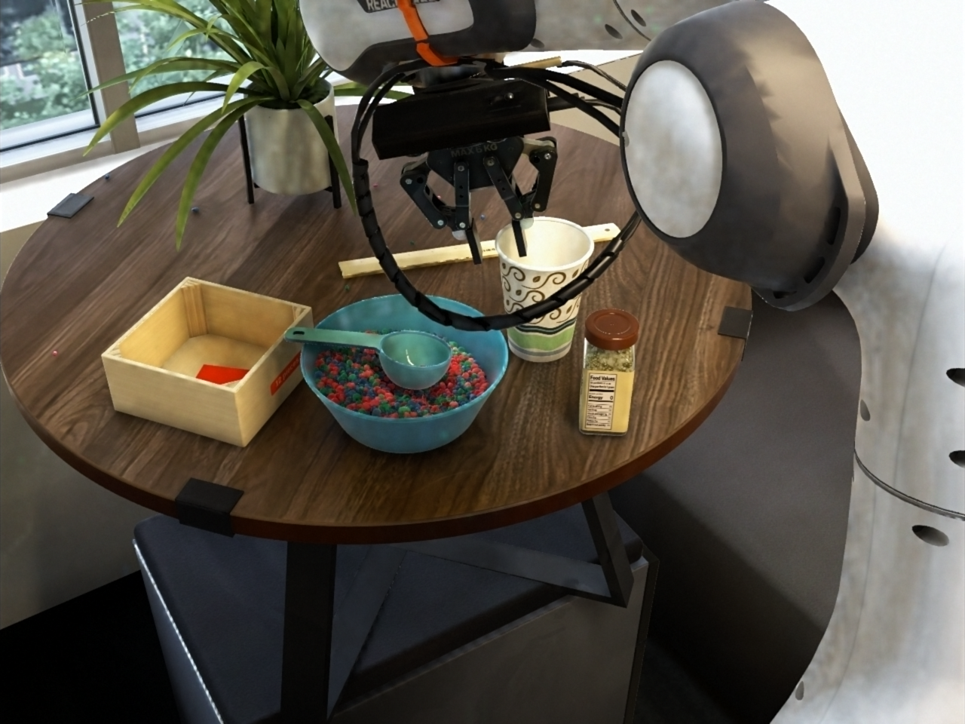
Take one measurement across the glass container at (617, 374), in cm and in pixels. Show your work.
Physical size ≈ 4.3 cm
Edges: (580, 385), (632, 389)
Size in the image = √((632 - 580)² + (389 - 385)²) = 52 px
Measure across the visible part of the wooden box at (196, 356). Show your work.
Physical size ≈ 15.8 cm
Edges: (119, 337), (299, 382)
Size in the image = √((299 - 119)² + (382 - 337)²) = 186 px
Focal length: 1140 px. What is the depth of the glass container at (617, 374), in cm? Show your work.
Distance = focal length × physical size / size in the image = 1140 × 4.3 / 52 = 94.3 cm
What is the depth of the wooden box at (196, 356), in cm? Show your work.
Distance = focal length × physical size / size in the image = 1140 × 15.8 / 186 = 96.8 cm
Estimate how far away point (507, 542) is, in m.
1.440
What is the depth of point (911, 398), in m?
0.416
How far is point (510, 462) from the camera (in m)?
0.952
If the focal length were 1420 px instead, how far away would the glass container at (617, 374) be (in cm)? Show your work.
Distance = focal length × physical size / size in the image = 1420 × 4.3 / 52 = 117.4 cm
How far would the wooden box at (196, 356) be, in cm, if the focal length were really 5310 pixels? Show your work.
Distance = focal length × physical size / size in the image = 5310 × 15.8 / 186 = 451.1 cm
